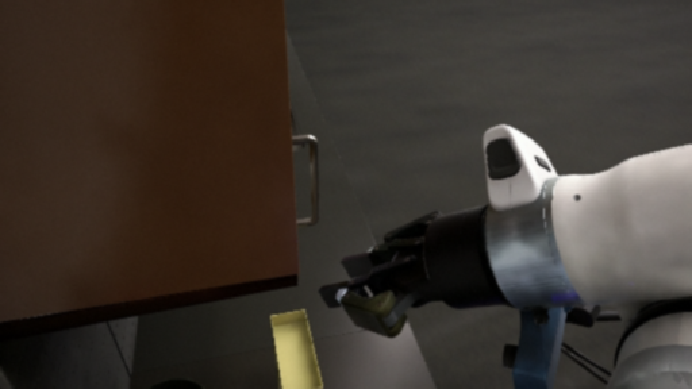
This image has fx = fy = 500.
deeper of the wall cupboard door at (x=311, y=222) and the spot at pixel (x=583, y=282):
The wall cupboard door at (x=311, y=222).
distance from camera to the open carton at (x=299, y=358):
0.86 metres.
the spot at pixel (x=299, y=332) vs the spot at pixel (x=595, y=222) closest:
The spot at pixel (x=595, y=222).
